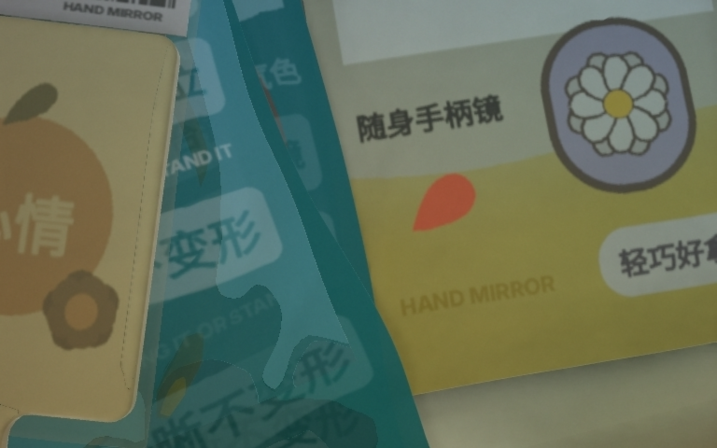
Q: ok so the surface at <418, 60> and the surface at <138, 275>, which one is further away from the camera in this shot
Answer in JSON.
A: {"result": "surface at <418, 60>"}
Q: Where along the depth axis is the surface at <511, 145>, counting from the camera? Measure in cm. Round it. Answer in JSON.
A: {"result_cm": 22}
Q: More than 50 cm between the camera and the surface at <580, 307>? Answer in JSON.
A: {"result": false}
Q: Please report the distance between the lens and the surface at <672, 228>. Measure in cm. Round it. Answer in JSON.
A: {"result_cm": 22}
Q: What's the depth to the surface at <499, 99>? Measure in cm. Round it. Answer in JSON.
A: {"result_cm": 22}
Q: Need depth of the surface at <673, 59> from the camera. Measure in cm. Round it. Answer in JSON.
A: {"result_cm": 22}
Q: For the log: distance between the surface at <672, 228> and the surface at <418, 60>? Measure in cm. Round it. Answer in JSON.
A: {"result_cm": 8}
